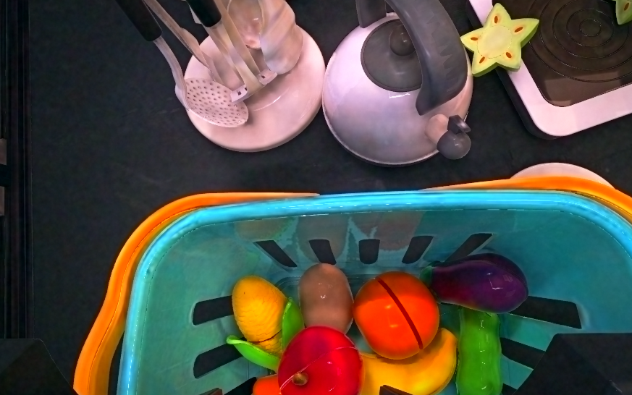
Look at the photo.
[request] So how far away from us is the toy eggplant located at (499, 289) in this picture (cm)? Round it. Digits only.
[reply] 19
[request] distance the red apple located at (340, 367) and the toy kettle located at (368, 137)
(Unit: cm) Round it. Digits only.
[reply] 16
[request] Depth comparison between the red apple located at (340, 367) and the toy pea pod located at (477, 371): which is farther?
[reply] toy pea pod
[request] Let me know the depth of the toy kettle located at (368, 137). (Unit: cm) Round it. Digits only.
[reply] 25
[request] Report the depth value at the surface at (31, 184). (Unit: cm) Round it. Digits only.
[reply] 34
